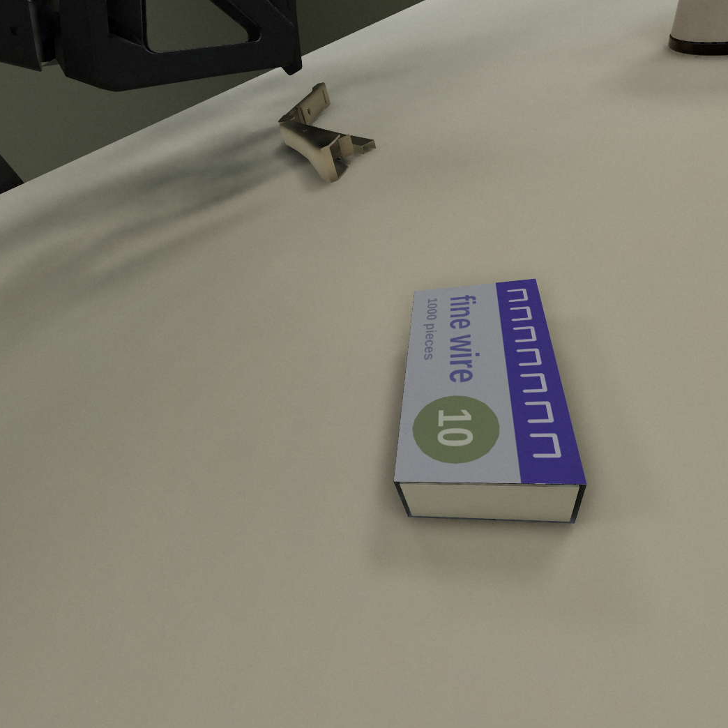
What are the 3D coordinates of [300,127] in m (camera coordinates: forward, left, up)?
(0.240, 0.036, 0.143)

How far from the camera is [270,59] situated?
6.89 inches

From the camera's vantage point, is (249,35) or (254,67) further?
(249,35)

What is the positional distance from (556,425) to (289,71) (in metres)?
0.346

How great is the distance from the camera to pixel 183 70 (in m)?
0.160

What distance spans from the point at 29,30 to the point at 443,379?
6.66 inches

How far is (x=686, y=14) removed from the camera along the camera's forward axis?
20.1cm

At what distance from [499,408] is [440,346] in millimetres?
19

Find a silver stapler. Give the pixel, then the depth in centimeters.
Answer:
(322, 152), 19.2 centimeters

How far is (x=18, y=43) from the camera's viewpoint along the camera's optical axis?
0.419 ft

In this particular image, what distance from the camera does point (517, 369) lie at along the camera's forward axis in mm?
71

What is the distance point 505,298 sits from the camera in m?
0.086

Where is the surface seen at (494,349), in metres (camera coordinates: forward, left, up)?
(0.076, -0.026, 0.002)

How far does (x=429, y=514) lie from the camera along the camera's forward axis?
7.0cm

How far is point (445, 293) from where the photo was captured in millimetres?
92

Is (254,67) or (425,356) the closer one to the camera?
(425,356)

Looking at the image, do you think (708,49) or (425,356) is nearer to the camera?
(425,356)

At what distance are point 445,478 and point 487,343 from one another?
3.0 centimetres
